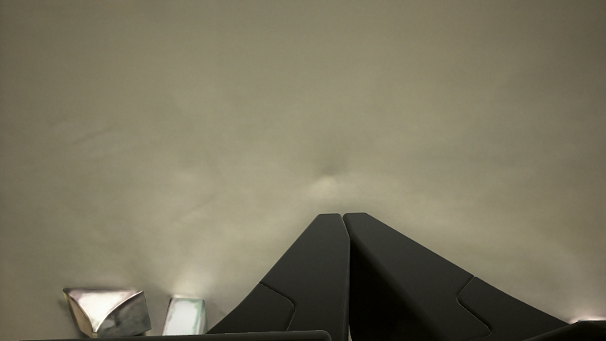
left or right from the jaws to the point at (x=562, y=276): Right
the point at (x=139, y=129) lateral position vs fingertips: Left by 0.036 m
side offset from the jaws to the point at (x=43, y=326): Left by 0.067 m
the point at (x=139, y=129) observed depth: 0.112 m
the point at (x=562, y=276) depth value: 0.125 m
